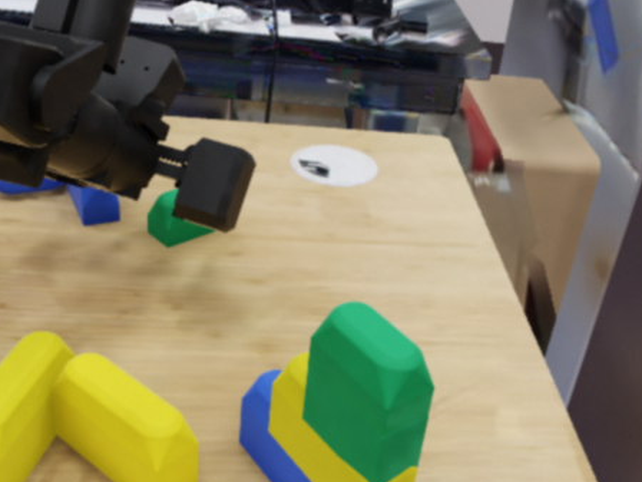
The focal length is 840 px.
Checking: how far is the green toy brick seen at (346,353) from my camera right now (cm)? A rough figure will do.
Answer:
42
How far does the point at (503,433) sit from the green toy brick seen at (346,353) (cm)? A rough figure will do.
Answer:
21
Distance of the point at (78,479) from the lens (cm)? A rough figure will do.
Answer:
52
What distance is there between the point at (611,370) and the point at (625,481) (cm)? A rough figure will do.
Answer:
34
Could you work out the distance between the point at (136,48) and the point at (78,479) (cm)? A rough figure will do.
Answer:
30
